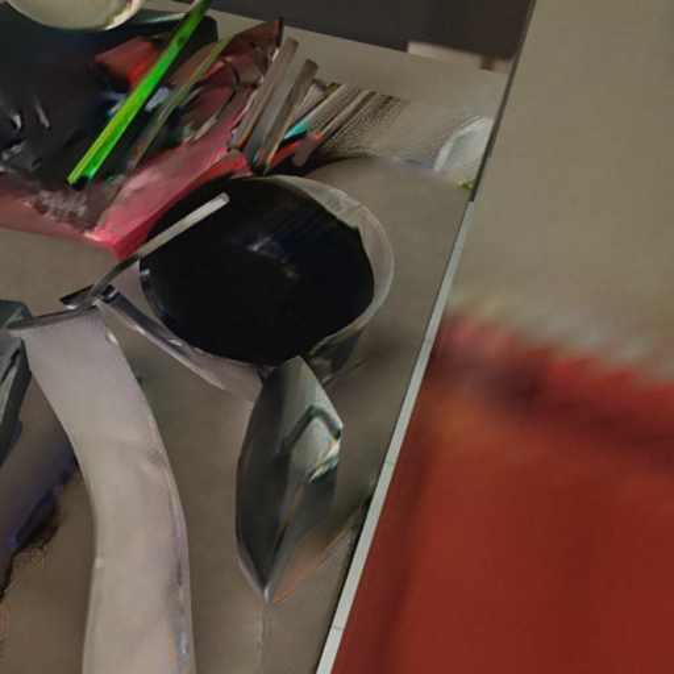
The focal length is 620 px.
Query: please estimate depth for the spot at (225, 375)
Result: 0.606 m
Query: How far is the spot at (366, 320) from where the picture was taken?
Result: 0.590 m
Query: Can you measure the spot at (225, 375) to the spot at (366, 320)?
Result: 0.148 m
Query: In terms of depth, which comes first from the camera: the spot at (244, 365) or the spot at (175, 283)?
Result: The spot at (244, 365)
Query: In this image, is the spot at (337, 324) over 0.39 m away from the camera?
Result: Yes
